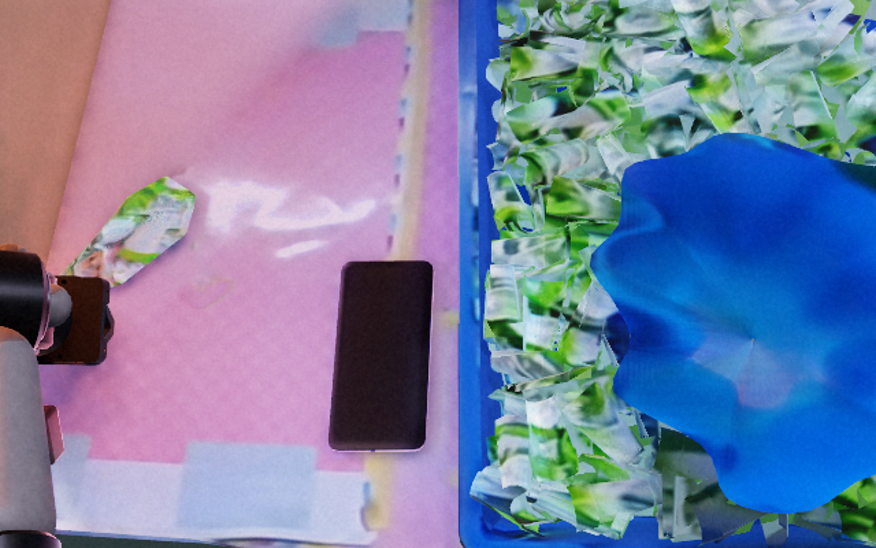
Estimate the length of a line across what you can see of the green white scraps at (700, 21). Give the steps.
Real size ~ 2.9 cm
Opposite edges: (684, 31), (715, 12)
Apparent size = sqrt((715 - 684)**2 + (31 - 12)**2) = 36 px
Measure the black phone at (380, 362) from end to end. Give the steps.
Real size ~ 16.6 cm
Opposite edges: (376, 450), (386, 260)
Apparent size = sqrt((386 - 376)**2 + (450 - 260)**2) = 190 px
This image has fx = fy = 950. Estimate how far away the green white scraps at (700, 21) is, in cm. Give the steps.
Depth = focal length * real size / apparent size = 950 * 2.9 / 36 = 76.5 cm
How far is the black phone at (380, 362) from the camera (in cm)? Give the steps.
Depth = focal length * real size / apparent size = 950 * 16.6 / 190 = 83.0 cm
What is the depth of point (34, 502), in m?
0.49
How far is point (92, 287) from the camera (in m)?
0.72
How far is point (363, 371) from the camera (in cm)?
79.3
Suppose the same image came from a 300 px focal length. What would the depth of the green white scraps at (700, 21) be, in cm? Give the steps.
Depth = focal length * real size / apparent size = 300 * 2.9 / 36 = 24.2 cm
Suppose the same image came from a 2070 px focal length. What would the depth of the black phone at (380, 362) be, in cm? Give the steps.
Depth = focal length * real size / apparent size = 2070 * 16.6 / 190 = 180.9 cm
